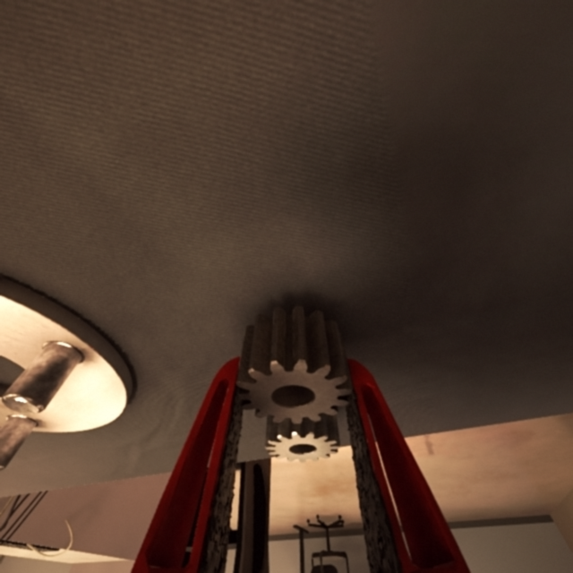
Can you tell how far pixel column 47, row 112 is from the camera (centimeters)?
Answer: 7.0 cm.
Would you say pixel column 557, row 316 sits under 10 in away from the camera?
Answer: Yes.
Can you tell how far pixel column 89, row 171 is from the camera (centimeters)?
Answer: 7.9 cm.
